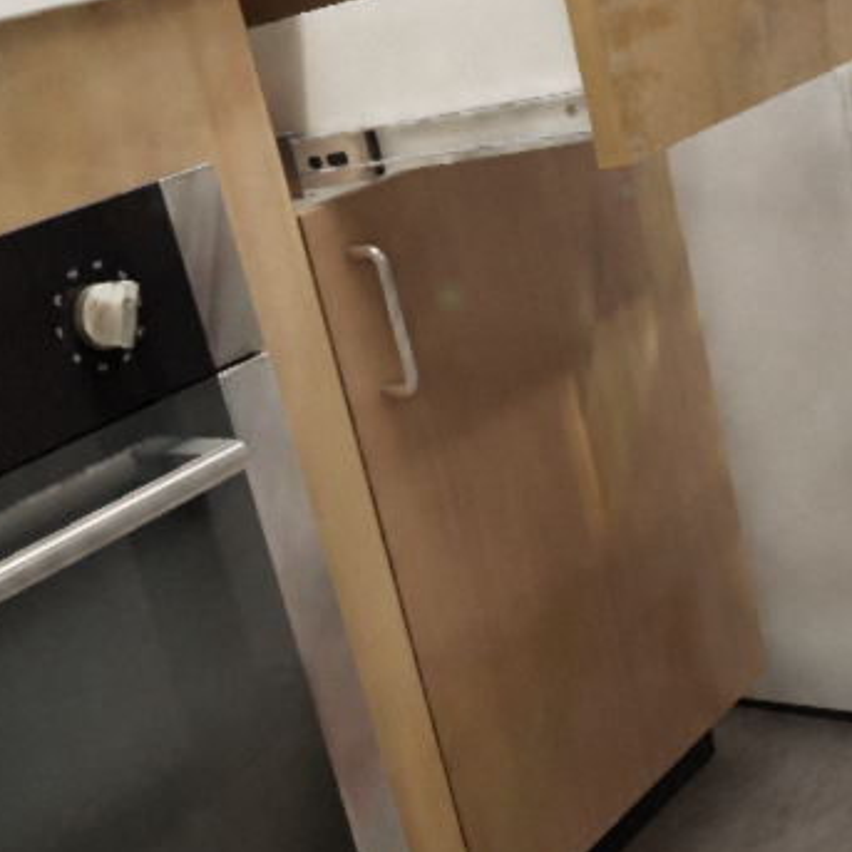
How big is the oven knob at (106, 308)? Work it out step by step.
Actual size: about 3.7 cm
Edges: (106, 283), (106, 349)
Size in pixels = 349 - 283 = 66 px
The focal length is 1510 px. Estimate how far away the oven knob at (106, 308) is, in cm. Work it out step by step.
Distance = focal length * actual size / size in pixels = 1510 * 3.7 / 66 = 84.7 cm
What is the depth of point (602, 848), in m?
1.401
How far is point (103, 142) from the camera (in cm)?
88.8
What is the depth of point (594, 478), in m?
1.254
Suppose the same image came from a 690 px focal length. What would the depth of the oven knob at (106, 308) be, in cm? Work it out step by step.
Distance = focal length * actual size / size in pixels = 690 * 3.7 / 66 = 38.7 cm
